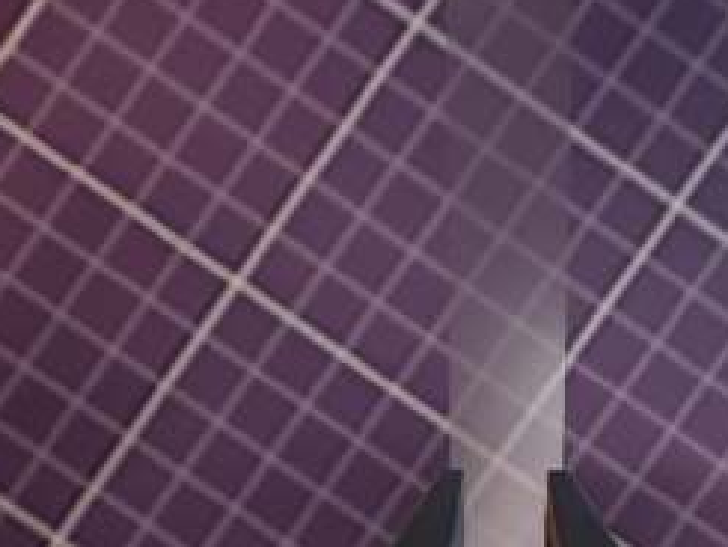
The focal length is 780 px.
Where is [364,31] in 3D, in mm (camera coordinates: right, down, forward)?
(0, -38, 123)

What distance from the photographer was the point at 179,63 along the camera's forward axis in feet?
0.420

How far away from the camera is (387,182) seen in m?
0.124

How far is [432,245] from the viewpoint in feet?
0.407

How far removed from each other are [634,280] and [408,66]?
4.9cm

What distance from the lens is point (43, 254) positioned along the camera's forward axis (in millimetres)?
135

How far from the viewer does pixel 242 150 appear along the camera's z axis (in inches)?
5.03

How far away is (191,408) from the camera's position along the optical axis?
0.437 feet

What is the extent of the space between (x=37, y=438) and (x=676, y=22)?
0.397 feet

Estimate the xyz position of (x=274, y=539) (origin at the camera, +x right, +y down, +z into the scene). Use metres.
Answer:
(-0.013, 0.042, 0.133)

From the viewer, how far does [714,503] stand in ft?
0.395

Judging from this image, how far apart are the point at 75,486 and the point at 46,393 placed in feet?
0.051

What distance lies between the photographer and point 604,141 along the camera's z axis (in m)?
0.118

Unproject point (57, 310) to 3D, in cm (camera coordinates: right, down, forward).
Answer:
(-4.7, 0.5, 13.5)

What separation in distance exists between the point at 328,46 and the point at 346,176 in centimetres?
2.1

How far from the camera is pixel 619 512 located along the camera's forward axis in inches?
4.84
